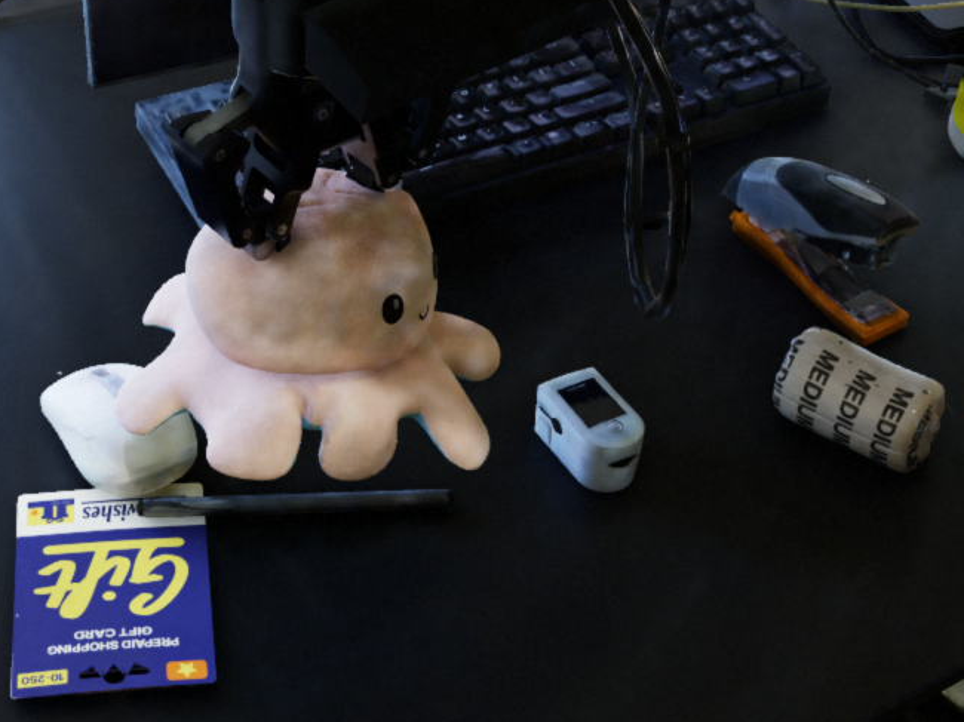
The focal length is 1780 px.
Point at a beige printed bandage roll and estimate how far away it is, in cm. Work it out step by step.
Location: (850, 378)
Edge pixels: (783, 362), (934, 434)
Size in the image = sqrt((934 - 783)^2 + (434 - 362)^2) = 167 px
Physical size: about 8.8 cm
Distance = focal length * physical size / size in the image = 1780 * 8.8 / 167 = 93.8 cm
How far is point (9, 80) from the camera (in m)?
1.193
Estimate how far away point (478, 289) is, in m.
1.042
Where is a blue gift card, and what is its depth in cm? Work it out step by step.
Location: (160, 621)
Edge pixels: (14, 597), (208, 584)
Size in the image = sqrt((208 - 14)^2 + (597 - 584)^2) = 194 px
Physical size: about 9.1 cm
Distance = focal length * physical size / size in the image = 1780 * 9.1 / 194 = 83.5 cm
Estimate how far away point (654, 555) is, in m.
0.886
